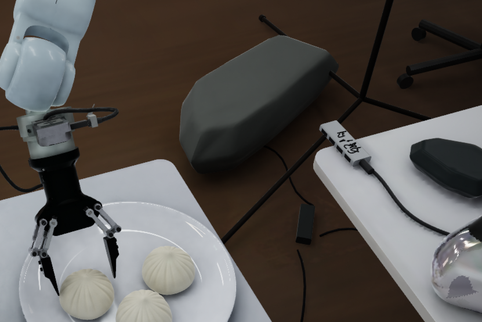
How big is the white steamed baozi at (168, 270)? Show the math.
Real span ≈ 7.7 cm
Endpoints: (142, 270), (194, 270)
Span in pixels = 194 - 142 = 52 px
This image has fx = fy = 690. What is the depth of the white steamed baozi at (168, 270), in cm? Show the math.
Distance from the camera = focal length · real span / span in pixels = 690 · 7.7 / 52 = 102.2 cm
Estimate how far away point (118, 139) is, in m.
2.41
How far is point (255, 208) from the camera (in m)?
2.09
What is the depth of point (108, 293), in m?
0.96
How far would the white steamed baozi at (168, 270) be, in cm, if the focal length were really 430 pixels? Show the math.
Distance from the camera = focal length · real span / span in pixels = 430 · 7.7 / 52 = 63.7 cm
